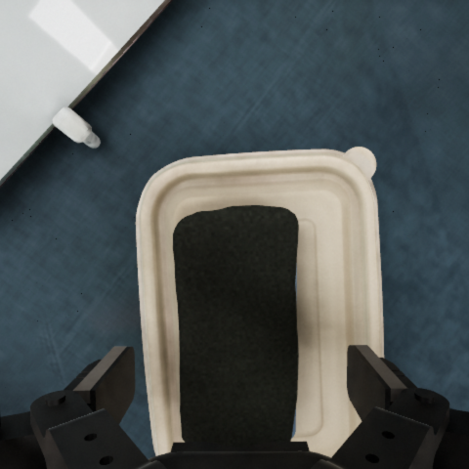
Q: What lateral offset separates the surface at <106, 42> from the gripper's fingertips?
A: Best guess: 7.5cm left.
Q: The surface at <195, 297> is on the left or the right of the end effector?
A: Going by the photo, left.
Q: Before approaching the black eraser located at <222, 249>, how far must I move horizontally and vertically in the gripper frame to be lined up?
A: Move the gripper 0.8cm left and 4.6cm up.
